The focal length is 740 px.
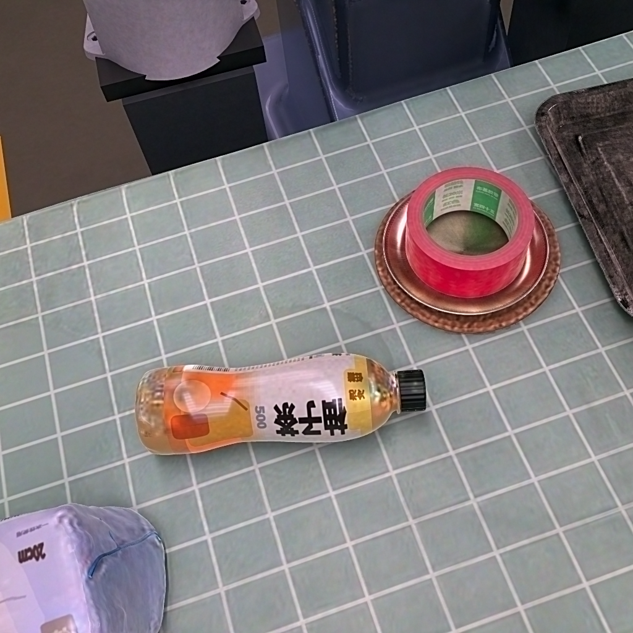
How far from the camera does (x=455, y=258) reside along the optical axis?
22.71 inches

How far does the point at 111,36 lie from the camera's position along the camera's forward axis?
0.73 meters

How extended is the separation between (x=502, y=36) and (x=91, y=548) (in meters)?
0.79

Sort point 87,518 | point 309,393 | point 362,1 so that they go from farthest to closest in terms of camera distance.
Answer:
1. point 362,1
2. point 309,393
3. point 87,518

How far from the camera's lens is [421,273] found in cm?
61.1

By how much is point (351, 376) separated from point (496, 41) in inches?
23.82

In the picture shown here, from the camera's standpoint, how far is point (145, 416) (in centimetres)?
52.2

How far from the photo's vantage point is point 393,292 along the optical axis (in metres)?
0.62

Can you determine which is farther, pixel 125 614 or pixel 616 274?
pixel 616 274

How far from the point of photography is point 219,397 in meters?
0.52

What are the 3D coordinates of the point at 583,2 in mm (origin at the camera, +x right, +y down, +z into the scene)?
(291, -342, 806)

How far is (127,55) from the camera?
74.1cm

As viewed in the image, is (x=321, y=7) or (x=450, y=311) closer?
(x=450, y=311)

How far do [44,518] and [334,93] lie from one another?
64.3cm

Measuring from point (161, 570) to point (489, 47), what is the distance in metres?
0.73

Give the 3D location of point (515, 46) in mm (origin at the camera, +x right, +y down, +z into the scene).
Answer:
(266, -362, 992)

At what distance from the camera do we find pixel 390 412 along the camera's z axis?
0.54m
